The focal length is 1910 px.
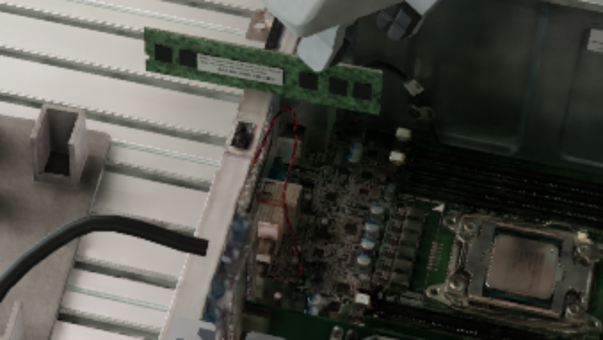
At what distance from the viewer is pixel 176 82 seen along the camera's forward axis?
126.2 cm

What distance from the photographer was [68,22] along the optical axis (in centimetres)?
130.6

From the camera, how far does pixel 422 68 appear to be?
1171 mm

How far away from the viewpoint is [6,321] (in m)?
1.116

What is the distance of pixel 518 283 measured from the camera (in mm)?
1122

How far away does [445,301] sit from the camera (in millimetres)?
1119

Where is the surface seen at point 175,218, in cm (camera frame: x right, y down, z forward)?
(-7.8, 3.0, 118.2)

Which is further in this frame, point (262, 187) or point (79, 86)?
point (79, 86)

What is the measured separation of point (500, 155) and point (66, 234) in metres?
0.711

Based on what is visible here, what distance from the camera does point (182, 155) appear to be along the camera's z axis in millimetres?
1217

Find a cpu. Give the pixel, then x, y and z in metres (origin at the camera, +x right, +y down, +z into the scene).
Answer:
(513,280), at (0.125, 0.065, 1.124)

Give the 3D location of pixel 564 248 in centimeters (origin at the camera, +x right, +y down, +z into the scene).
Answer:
(15.8, 4.7, 114.3)

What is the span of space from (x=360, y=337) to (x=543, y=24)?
22.7cm

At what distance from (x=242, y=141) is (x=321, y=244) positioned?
0.168 m

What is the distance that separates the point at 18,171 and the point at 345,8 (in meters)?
0.389

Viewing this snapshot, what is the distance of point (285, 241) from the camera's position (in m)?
1.147

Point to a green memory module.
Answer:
(241, 70)
